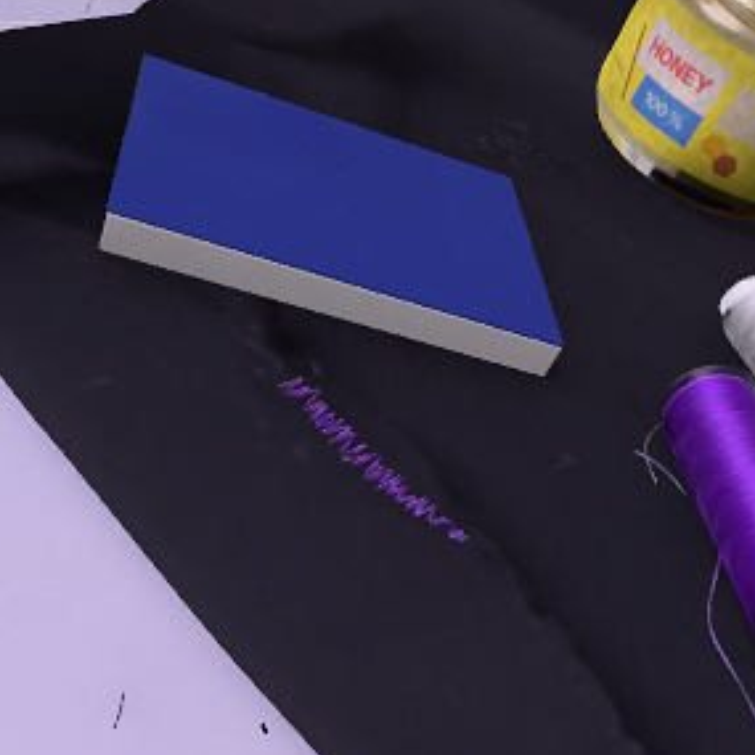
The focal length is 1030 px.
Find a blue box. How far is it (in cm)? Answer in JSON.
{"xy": [189, 152], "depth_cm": 20.7}
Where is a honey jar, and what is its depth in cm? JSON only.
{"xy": [711, 49], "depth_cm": 27.9}
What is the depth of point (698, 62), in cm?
28.2
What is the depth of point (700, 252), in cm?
28.7
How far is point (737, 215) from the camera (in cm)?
30.6
